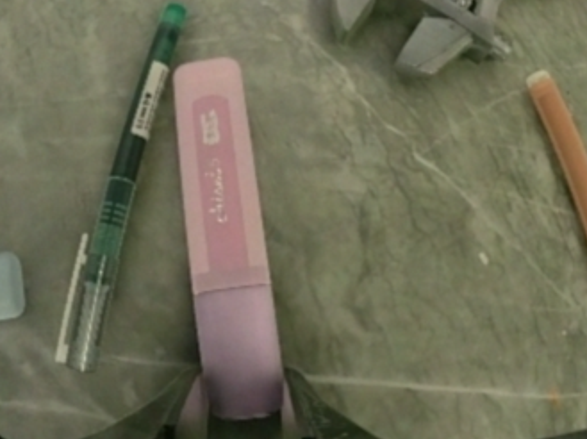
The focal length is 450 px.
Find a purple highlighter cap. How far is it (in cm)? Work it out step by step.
Position in the image: (234, 356)
Endpoints: (232, 289), (248, 417)
Apparent size = √((248 - 232)² + (417 - 289)²) = 129 px
Actual size ≈ 3.9 cm
Depth = focal length · actual size / apparent size = 450 · 3.9 / 129 = 13.6 cm
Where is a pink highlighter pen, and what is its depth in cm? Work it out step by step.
Position in the image: (229, 215)
Endpoints: (182, 178), (254, 169)
Apparent size = √((254 - 182)² + (178 - 169)²) = 73 px
Actual size ≈ 2.3 cm
Depth = focal length · actual size / apparent size = 450 · 2.3 / 73 = 14.2 cm
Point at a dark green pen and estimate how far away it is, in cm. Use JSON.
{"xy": [109, 245], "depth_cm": 14.4}
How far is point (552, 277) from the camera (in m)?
0.153
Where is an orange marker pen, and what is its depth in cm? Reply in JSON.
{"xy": [584, 181], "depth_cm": 14.6}
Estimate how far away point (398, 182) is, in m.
0.158
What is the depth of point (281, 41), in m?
0.166
